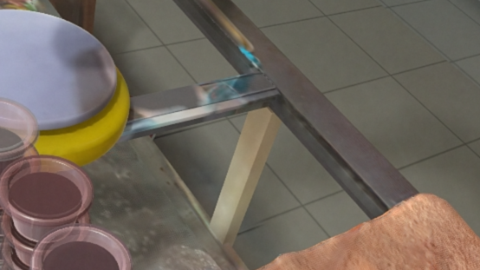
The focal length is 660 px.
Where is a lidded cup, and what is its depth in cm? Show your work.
Location: (20, 189)
Endpoints: (5, 212), (84, 171)
Size in pixels = sqrt((84 - 5)**2 + (212 - 171)**2) = 89 px
Actual size ~ 4.6 cm
Depth = focal length * actual size / size in pixels = 660 * 4.6 / 89 = 34.1 cm
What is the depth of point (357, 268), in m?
0.50
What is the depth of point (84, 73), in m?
0.53
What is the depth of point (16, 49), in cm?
53.0
